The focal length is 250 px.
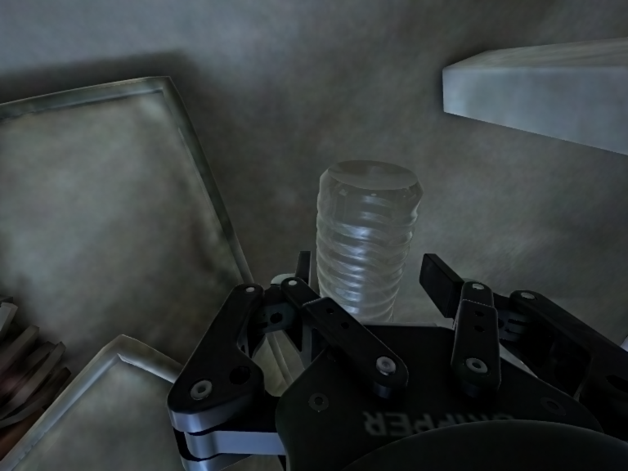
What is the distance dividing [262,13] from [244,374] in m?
0.128

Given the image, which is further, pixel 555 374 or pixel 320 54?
pixel 320 54

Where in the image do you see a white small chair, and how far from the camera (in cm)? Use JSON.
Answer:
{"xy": [562, 81], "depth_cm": 9.2}

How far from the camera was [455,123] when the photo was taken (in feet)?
0.600

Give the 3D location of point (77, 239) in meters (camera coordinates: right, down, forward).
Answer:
(-0.091, 0.001, 0.097)

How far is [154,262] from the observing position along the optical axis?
10.7cm

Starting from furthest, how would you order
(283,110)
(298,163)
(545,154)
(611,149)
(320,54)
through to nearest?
(545,154), (298,163), (283,110), (320,54), (611,149)

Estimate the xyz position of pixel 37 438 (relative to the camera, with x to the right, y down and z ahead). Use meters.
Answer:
(-0.083, 0.061, 0.076)

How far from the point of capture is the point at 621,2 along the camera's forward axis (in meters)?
0.144

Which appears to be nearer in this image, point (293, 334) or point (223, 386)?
point (223, 386)

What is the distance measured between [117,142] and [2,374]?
0.093m

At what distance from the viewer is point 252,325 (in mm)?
115

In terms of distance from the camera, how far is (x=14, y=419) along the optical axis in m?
0.096

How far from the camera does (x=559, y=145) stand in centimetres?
19.3

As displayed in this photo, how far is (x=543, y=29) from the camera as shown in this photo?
152 mm

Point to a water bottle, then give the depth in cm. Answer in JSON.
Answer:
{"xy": [371, 271], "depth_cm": 14.2}

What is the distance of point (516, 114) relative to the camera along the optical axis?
4.53 inches

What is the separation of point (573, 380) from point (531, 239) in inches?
6.98

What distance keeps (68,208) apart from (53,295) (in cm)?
3.5
